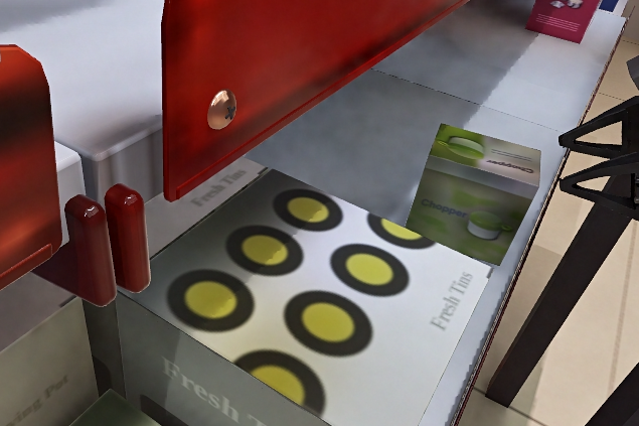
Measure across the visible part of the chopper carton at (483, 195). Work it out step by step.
Real size ≈ 11.1 cm
Edge pixels: (421, 175), (527, 210)
Apparent size = √((527 − 421)² + (210 − 175)²) = 112 px
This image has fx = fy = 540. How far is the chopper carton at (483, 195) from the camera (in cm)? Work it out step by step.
Distance from the camera = focal length × real size ÷ apparent size = 540 × 11.1 ÷ 112 = 53.5 cm
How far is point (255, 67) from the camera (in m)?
0.140
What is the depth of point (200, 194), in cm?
28.6
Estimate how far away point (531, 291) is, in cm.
163.0
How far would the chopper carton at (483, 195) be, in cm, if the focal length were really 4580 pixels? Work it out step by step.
Distance from the camera = focal length × real size ÷ apparent size = 4580 × 11.1 ÷ 112 = 453.9 cm
